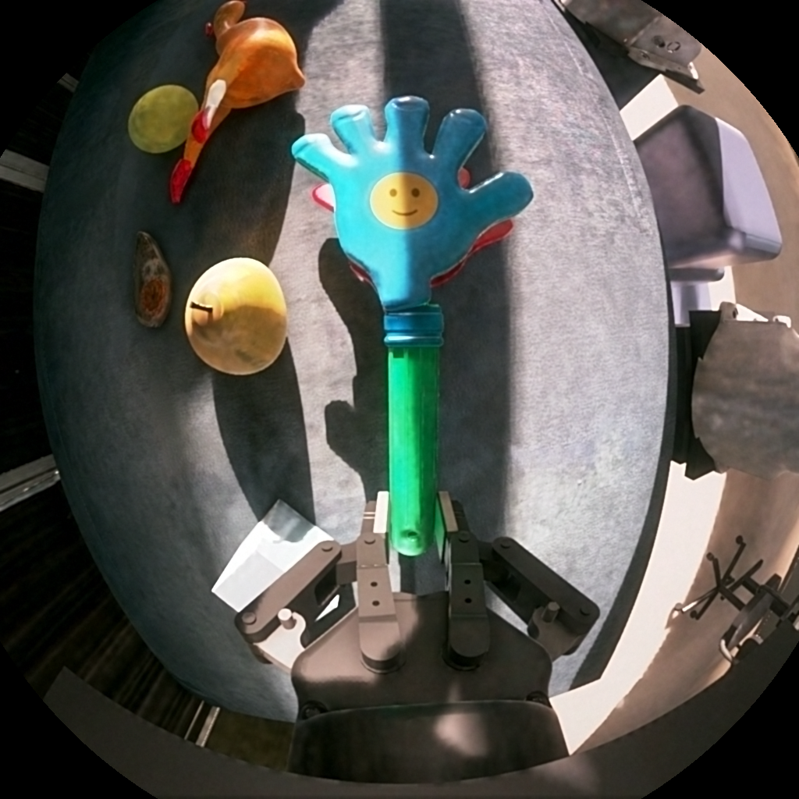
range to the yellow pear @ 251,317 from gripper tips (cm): 13.5
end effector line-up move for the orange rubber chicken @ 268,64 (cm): 10.4 to the left and 30.8 up
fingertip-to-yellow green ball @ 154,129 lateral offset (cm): 20.3 to the left
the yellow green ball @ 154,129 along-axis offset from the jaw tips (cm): 4.7
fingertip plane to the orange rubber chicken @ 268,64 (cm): 5.0
